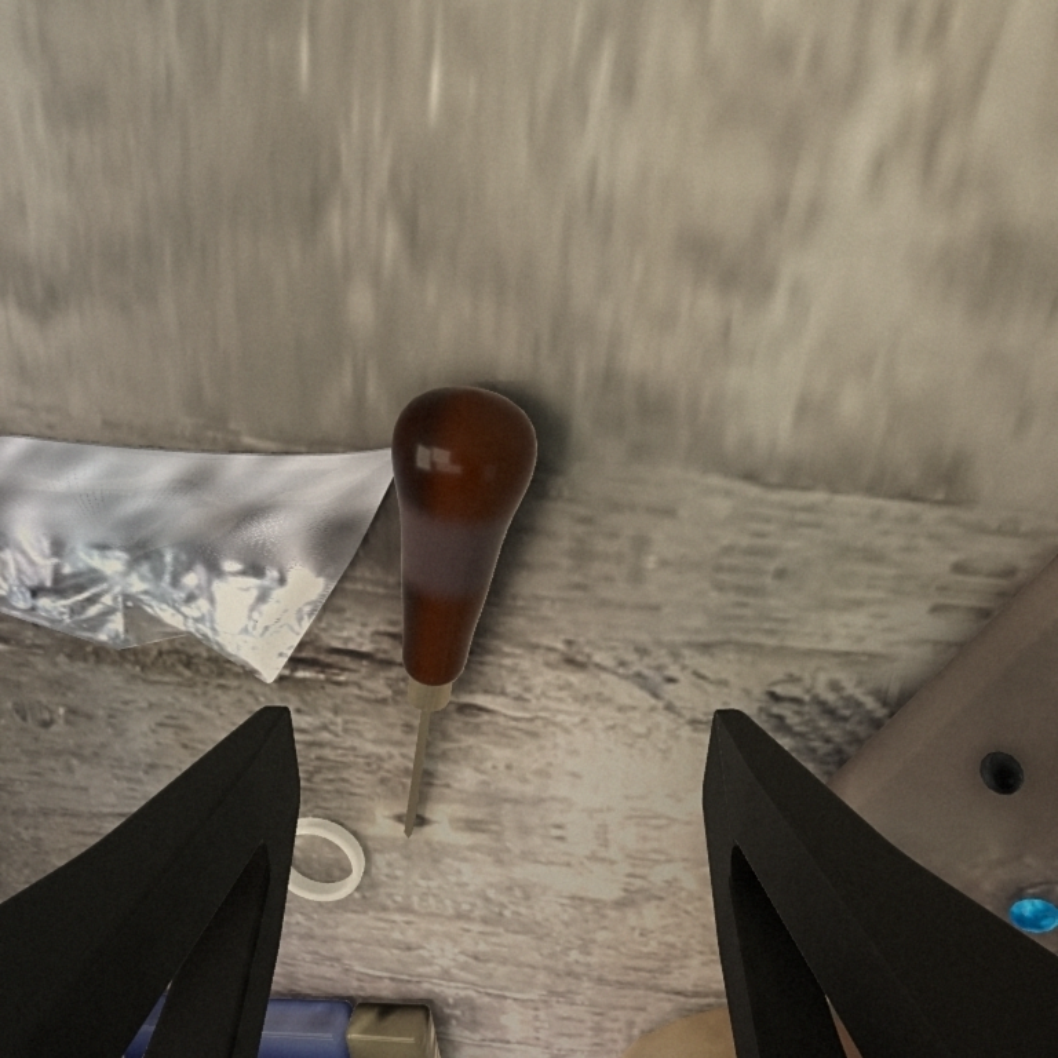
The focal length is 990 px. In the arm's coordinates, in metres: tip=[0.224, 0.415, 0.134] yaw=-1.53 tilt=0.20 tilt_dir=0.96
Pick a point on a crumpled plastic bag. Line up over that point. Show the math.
Crumpled plastic bag: at (267, 515)
Spot straight below the gripper: (571, 505)
Error right in the image ≈ -0.056 m
Error up in the image ≈ -0.005 m
Image right, in the arm's axes = (cos(yaw), sin(yaw)) = (cos(-1.53), sin(-1.53)) = (0.041, -0.999)
Image up, in the arm's axes = (-sin(yaw), cos(yaw)) = (0.999, 0.041)
Move = error right × image right + error up × image up = -0.056 × (0.041, -0.999) + (-0.005) × (0.999, 0.041) = (-0.007, 0.056) m
Target = tip + move = (0.224, 0.415) + (-0.007, 0.056) = (0.217, 0.471) m
Distance to move = √((-0.007)² + 0.056²) = 0.056 m
Already lined up (within 0.02 m)? 0.056 ≥ 0.02, so no
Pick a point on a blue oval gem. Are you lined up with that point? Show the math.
Blue oval gem: at (1038, 918)
Spot straight below the gripper: (571, 505)
Error right in the image ≈ 0.090 m
Error up in the image ≈ -0.068 m
Image right, in the arm's axes = (cos(yaw), sin(yaw)) = (cos(-1.53), sin(-1.53)) = (0.041, -0.999)
Image up, in the arm's axes = (-sin(yaw), cos(yaw)) = (0.999, 0.041)
Move = error right × image right + error up × image up = 0.090 × (0.041, -0.999) + (-0.068) × (0.999, 0.041) = (-0.064, -0.093) m
Target = tip + move = (0.224, 0.415) + (-0.064, -0.093) = (0.160, 0.322) m
Distance to move = √((-0.064)² + (-0.093)²) = 0.113 m
Lined up (within 0.02 m)? 0.113 ≥ 0.02, so no
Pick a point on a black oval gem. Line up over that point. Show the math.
Black oval gem: at (1006, 777)
Spot straight below the gripper: (571, 505)
Error right in the image ≈ 0.079 m
Error up in the image ≈ -0.038 m
Image right, in the arm's axes = (cos(yaw), sin(yaw)) = (cos(-1.53), sin(-1.53)) = (0.041, -0.999)
Image up, in the arm's axes = (-sin(yaw), cos(yaw)) = (0.999, 0.041)
Move = error right × image right + error up × image up = 0.079 × (0.041, -0.999) + (-0.038) × (0.999, 0.041) = (-0.035, -0.080) m
Target = tip + move = (0.224, 0.415) + (-0.035, -0.080) = (0.189, 0.335) m
Distance to move = √((-0.035)² + (-0.080)²) = 0.087 m
Already lined up (within 0.02 m)? 0.087 ≥ 0.02, so no
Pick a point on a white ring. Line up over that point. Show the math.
White ring: at (327, 830)
Spot straight below the gripper: (571, 505)
Error right in the image ≈ -0.050 m
Error up in the image ≈ -0.079 m
Image right, in the arm's axes = (cos(yaw), sin(yaw)) = (cos(-1.53), sin(-1.53)) = (0.041, -0.999)
Image up, in the arm's axes = (-sin(yaw), cos(yaw)) = (0.999, 0.041)
Move = error right × image right + error up × image up = -0.050 × (0.041, -0.999) + (-0.079) × (0.999, 0.041) = (-0.081, 0.047) m
Target = tip + move = (0.224, 0.415) + (-0.081, 0.047) = (0.143, 0.462) m
Distance to move = √((-0.081)² + 0.047²) = 0.094 m
Already lined up (within 0.02 m)? 0.094 ≥ 0.02, so no
